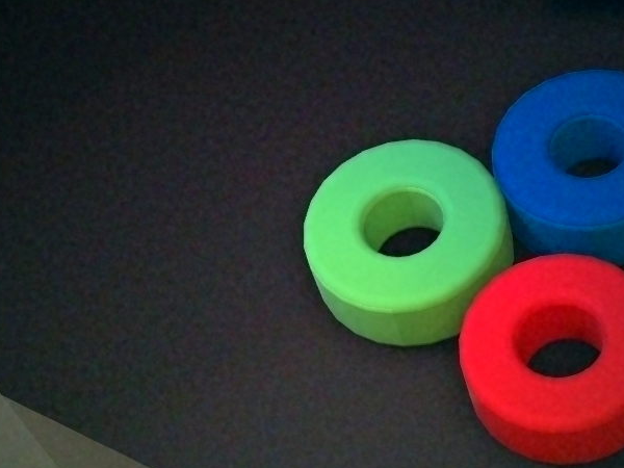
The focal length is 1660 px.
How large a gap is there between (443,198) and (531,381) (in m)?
0.042

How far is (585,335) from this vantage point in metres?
0.294

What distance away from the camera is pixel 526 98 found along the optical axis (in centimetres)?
31.1

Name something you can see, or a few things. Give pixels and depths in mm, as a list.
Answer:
- red ring-shaped toy [544,286]: 288 mm
- green toy ring [409,287]: 294 mm

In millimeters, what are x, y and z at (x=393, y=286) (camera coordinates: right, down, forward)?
(15, 9, 295)

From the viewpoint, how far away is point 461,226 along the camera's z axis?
0.980 ft

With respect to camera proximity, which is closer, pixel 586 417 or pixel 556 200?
pixel 586 417

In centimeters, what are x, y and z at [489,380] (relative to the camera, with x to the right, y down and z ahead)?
(3.0, 2.5, 28.0)

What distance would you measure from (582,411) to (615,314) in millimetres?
19

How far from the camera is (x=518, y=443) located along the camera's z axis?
11.15 inches

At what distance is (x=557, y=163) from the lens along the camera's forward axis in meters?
0.312

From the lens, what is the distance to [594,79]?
31.0 centimetres

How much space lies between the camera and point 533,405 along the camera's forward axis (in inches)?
10.87

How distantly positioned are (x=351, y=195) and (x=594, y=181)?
0.045m

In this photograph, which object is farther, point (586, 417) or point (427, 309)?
point (427, 309)

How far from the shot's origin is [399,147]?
0.312 metres

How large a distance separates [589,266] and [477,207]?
24mm
